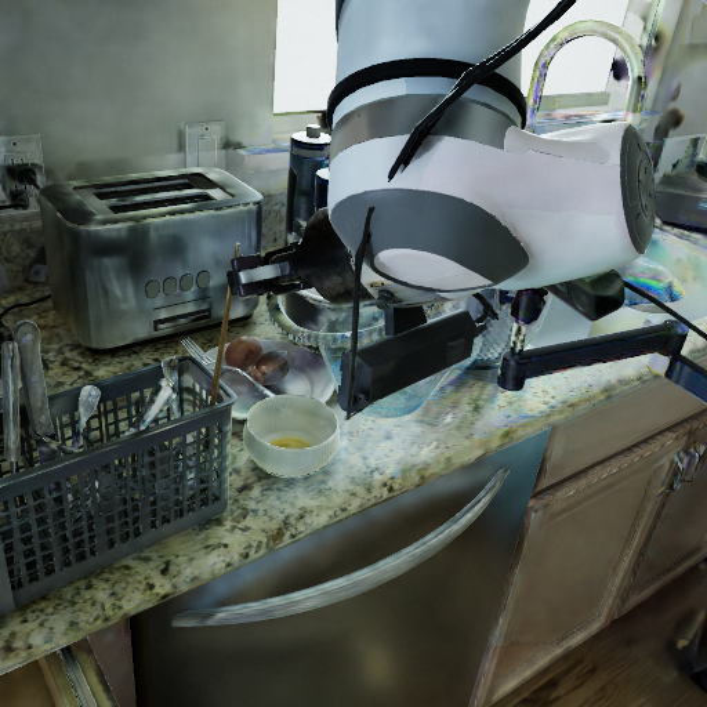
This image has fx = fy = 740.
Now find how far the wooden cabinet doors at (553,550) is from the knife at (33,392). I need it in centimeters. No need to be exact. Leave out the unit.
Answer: 96
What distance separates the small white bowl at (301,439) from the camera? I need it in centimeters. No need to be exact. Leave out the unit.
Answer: 87
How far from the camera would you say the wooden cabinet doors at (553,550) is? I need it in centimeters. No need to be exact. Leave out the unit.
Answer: 131
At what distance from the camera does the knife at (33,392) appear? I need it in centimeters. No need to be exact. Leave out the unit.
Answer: 65
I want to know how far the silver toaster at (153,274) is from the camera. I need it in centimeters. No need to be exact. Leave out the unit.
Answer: 97
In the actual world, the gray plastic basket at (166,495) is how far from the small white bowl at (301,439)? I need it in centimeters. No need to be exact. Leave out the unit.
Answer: 18
